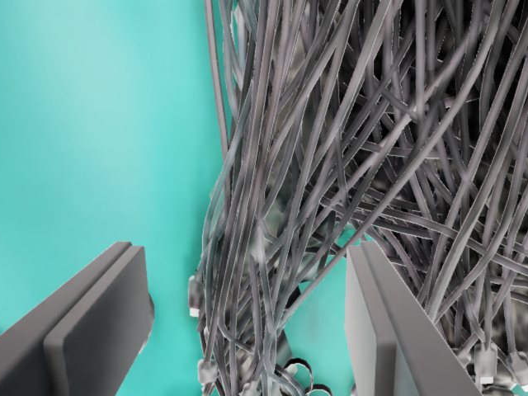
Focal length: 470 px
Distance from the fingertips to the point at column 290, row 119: 9 centimeters.
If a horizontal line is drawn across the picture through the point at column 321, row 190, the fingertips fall below it.
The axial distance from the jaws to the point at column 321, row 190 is 9 centimeters.
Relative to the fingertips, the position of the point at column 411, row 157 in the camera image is higher.
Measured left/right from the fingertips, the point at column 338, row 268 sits 4 centimeters to the right.
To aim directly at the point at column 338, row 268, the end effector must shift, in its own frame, down.
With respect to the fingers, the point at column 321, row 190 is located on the right.
